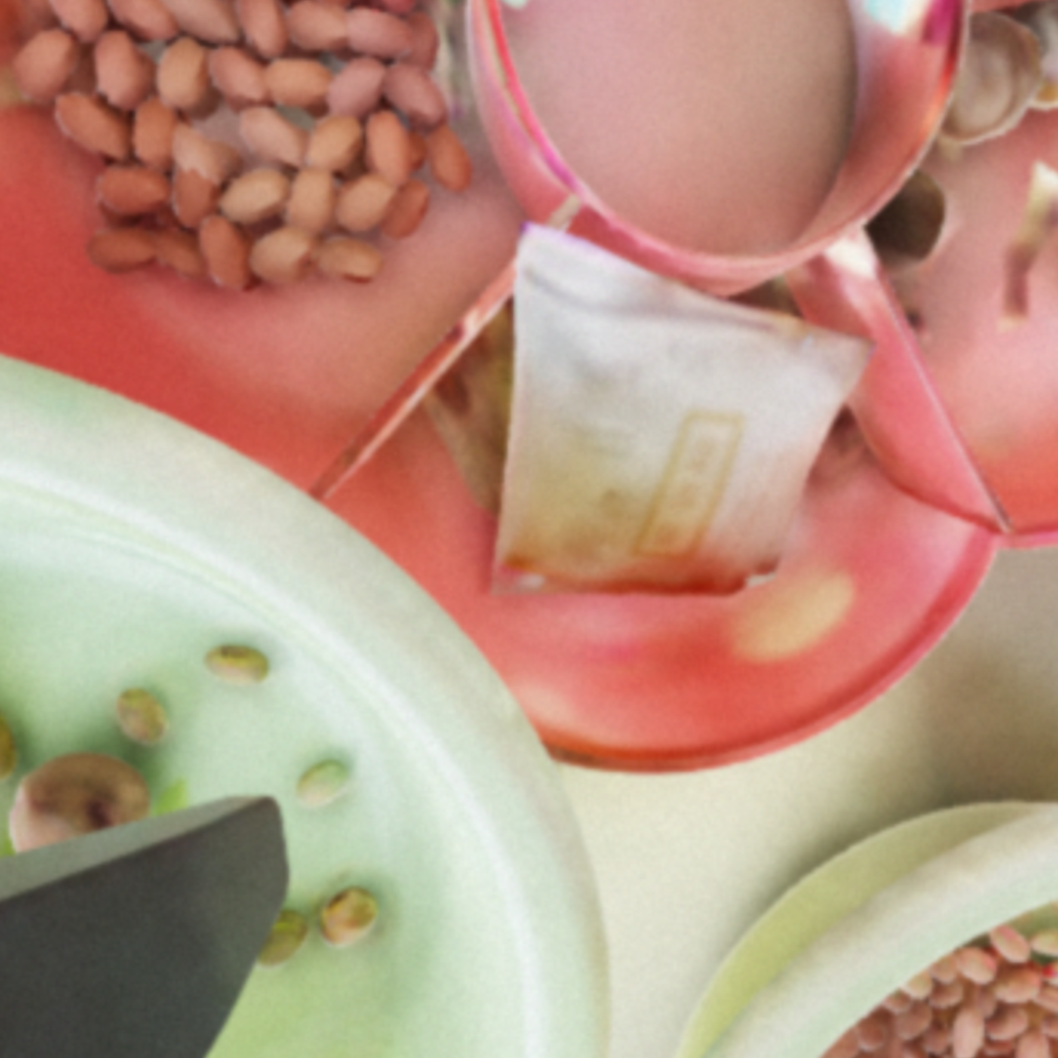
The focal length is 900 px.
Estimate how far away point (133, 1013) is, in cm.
6.3
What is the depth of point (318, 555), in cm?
13.4
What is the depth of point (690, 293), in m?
0.170
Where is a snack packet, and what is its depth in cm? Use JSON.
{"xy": [656, 444], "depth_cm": 18.3}
